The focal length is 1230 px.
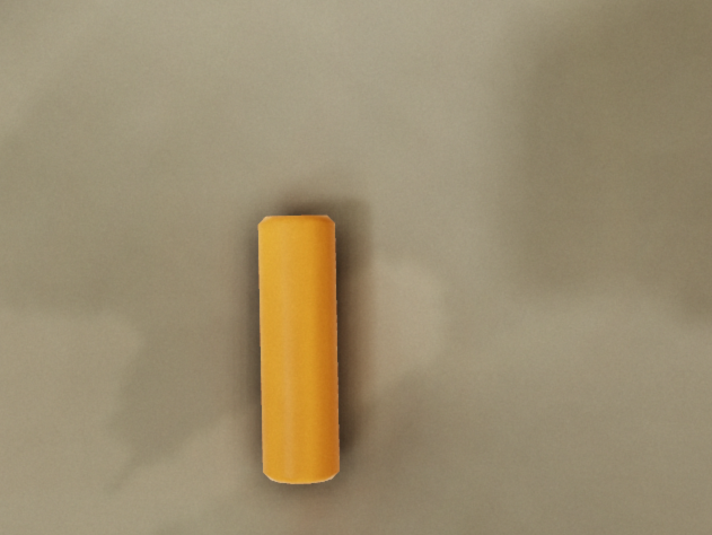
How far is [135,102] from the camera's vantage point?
8.21 inches

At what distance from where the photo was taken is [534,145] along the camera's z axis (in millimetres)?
209

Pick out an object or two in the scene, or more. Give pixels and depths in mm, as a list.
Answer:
- small orange cylinder (305, 244): 196 mm

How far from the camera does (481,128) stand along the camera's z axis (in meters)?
0.209

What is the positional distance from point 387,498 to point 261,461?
0.023m

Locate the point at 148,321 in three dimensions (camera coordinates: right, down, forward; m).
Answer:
(-0.035, 0.009, 0.209)

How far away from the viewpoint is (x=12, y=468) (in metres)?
0.210

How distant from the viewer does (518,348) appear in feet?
0.690

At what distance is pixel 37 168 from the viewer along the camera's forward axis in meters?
0.209

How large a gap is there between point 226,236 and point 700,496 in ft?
0.302

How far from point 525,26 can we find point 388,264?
0.153ft

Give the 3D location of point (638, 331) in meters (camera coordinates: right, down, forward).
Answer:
(0.048, 0.011, 0.210)

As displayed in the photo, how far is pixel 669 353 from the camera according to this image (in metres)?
0.211

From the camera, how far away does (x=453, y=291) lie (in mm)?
210

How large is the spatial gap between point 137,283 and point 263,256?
0.081 ft
